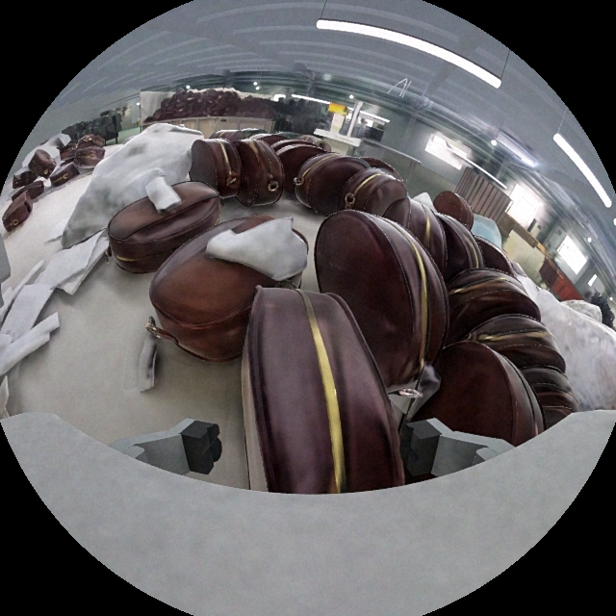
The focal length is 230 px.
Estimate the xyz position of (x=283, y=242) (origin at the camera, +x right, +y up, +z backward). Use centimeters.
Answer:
(-2.3, 6.1, -20.1)

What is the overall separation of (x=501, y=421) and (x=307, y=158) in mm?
656

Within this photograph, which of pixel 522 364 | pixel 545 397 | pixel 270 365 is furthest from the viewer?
pixel 522 364

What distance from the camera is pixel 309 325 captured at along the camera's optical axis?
11.9 cm

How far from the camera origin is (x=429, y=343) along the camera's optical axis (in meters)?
0.189

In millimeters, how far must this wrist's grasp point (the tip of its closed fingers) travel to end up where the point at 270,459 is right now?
18

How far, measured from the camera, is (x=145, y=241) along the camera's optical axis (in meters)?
0.270

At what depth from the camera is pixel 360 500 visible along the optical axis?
0.099 ft

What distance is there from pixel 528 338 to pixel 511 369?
14.0 centimetres

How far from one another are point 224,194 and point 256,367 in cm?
48.6

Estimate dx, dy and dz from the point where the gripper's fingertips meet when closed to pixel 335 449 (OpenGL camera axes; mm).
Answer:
(11, -5, -2)

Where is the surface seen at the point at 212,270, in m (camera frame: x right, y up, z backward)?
(-0.103, 0.040, -0.226)

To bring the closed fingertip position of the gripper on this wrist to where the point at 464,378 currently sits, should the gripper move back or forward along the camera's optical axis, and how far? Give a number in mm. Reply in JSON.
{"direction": "forward", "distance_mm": 81}

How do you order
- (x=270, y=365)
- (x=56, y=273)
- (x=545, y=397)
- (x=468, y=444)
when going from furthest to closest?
1. (x=56, y=273)
2. (x=545, y=397)
3. (x=270, y=365)
4. (x=468, y=444)

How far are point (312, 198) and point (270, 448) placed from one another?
1.701ft

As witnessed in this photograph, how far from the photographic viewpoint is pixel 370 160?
614 mm

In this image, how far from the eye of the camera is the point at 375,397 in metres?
0.098

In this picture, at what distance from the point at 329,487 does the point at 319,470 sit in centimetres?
1.2

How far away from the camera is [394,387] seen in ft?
0.641

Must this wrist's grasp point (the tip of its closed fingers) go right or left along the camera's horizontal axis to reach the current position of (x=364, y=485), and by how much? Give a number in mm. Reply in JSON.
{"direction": "right", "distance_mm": 26}

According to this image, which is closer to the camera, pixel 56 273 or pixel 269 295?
pixel 269 295

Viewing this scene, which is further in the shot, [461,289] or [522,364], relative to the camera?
[461,289]

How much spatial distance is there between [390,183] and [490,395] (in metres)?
0.479

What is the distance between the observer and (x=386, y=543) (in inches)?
0.73

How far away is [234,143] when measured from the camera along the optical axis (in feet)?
1.474

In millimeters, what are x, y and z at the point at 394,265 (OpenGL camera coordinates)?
(75, 37, -185)

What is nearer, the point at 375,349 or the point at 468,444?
the point at 468,444
